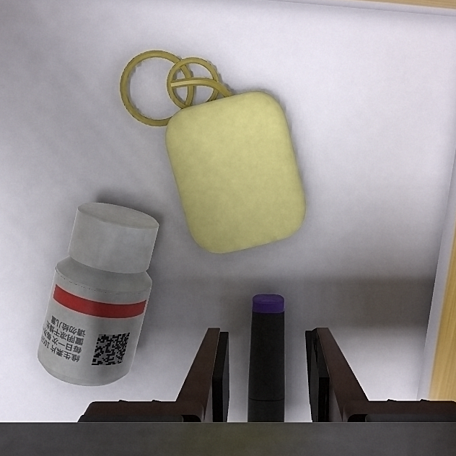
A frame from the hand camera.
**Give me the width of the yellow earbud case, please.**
The real-world width of the yellow earbud case is close to 45 millimetres.

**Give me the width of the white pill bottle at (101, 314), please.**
The white pill bottle at (101, 314) measures 35 millimetres across.

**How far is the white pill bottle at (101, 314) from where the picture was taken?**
The distance between the lens and the white pill bottle at (101, 314) is 197 millimetres.

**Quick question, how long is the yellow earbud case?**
From one end to the other, the yellow earbud case is roughly 78 millimetres.

